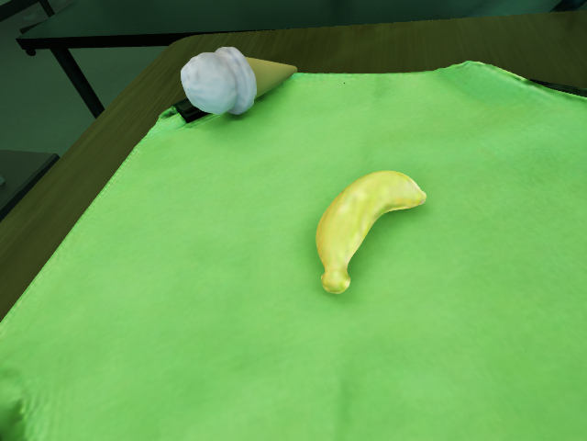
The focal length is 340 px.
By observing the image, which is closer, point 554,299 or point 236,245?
point 554,299

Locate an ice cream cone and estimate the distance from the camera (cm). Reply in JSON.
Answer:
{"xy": [229, 80], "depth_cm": 19.5}

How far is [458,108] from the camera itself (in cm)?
20.1

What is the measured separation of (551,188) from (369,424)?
0.131m

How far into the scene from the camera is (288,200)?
6.72 inches

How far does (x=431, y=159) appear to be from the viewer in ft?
0.565

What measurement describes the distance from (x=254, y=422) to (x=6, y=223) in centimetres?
18.1

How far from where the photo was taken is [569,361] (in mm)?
108

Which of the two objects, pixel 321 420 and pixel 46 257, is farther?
pixel 46 257

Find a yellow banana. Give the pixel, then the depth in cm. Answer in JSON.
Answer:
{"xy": [373, 197], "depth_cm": 13.9}

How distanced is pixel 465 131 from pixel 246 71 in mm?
128

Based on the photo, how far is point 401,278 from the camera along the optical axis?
0.135m

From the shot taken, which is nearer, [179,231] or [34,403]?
[34,403]

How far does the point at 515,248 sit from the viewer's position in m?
0.137

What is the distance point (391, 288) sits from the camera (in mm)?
133

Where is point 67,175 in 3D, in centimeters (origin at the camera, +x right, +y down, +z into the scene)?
(-14.2, -2.8, 21.4)

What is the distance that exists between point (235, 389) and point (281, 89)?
0.639 ft

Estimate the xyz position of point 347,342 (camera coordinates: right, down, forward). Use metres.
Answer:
(0.019, 0.043, 0.121)

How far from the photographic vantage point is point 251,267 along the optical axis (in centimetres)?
14.7
